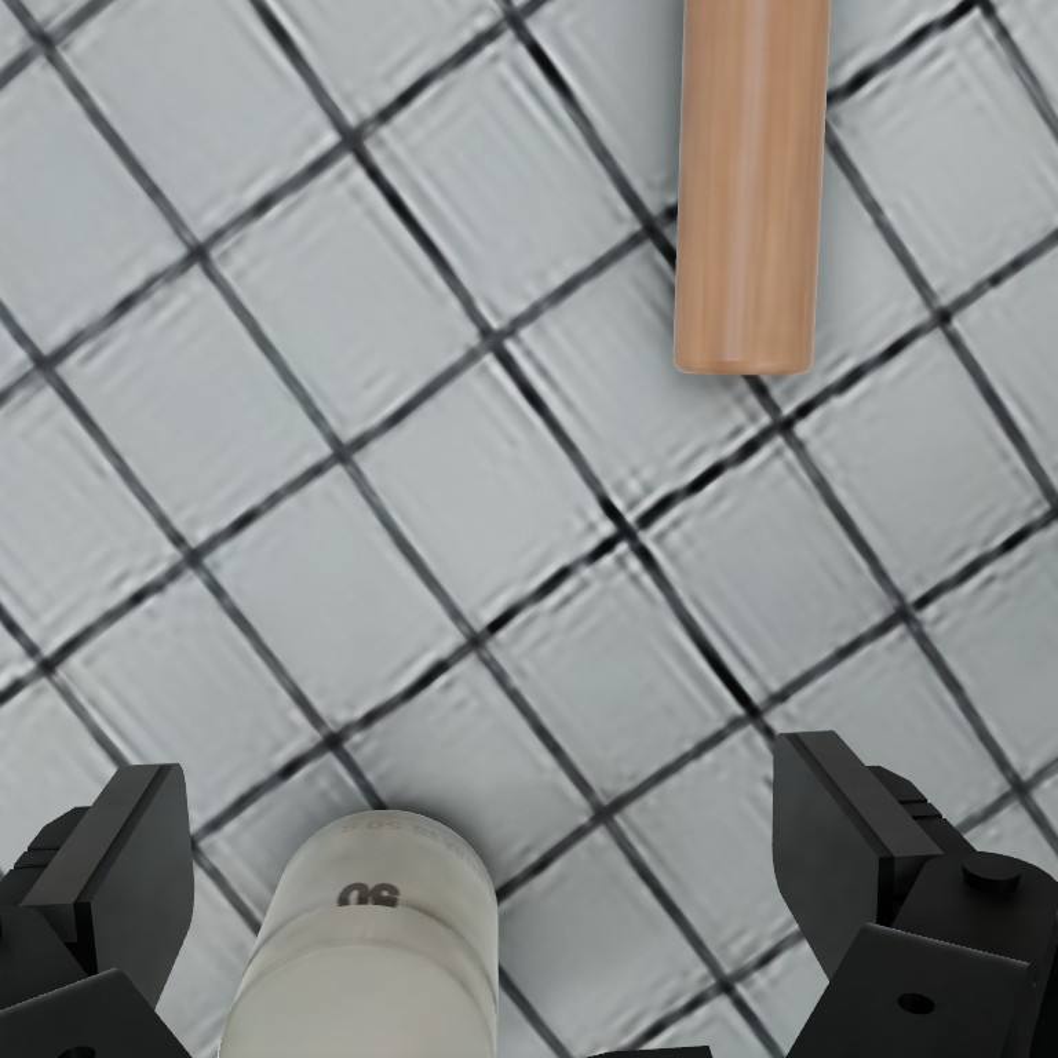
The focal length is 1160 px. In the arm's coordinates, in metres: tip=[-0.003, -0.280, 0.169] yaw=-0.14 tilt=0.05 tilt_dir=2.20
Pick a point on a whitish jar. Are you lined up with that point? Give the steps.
Whitish jar: pixel (416, 863)
Going straight down, the gripper lands at: (489, 636)
Offset right in the image ≈ -0.015 m
Offset up in the image ≈ -0.037 m
Image right, in the arm's axes = (cos(yaw), sin(yaw)) = (cos(-0.14), sin(-0.14)) = (0.990, -0.140)
Image up, in the arm's axes = (-sin(yaw), cos(yaw)) = (0.140, 0.990)
Move = offset right · image right + offset up · image up = -0.015 · (0.990, -0.140) + (-0.037) · (0.140, 0.990) = (-0.020, -0.035) m
Goal = tip + move = (-0.003, -0.280) + (-0.020, -0.035) = (-0.023, -0.315) m
Distance to move = √((-0.020)² + (-0.035)²) = 0.040 m
Lined up (within 0.02 m)? 0.040 ≥ 0.02, so no
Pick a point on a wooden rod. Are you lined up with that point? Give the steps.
Wooden rod: pixel (780, 113)
Going straight down, the gripper lands at: (489, 636)
Offset right in the image ≈ 0.054 m
Offset up in the image ≈ 0.098 m
Image right, in the arm's axes = (cos(yaw), sin(yaw)) = (cos(-0.14), sin(-0.14)) = (0.990, -0.140)
Image up, in the arm's axes = (-sin(yaw), cos(yaw)) = (0.140, 0.990)
Move = offset right · image right + offset up · image up = 0.054 · (0.990, -0.140) + 0.098 · (0.140, 0.990) = (0.067, 0.089) m
Goal = tip + move = (-0.003, -0.280) + (0.067, 0.089) = (0.064, -0.191) m
Distance to move = √(0.067² + 0.089²) = 0.111 m
Lined up (within 0.02 m)? 0.111 ≥ 0.02, so no
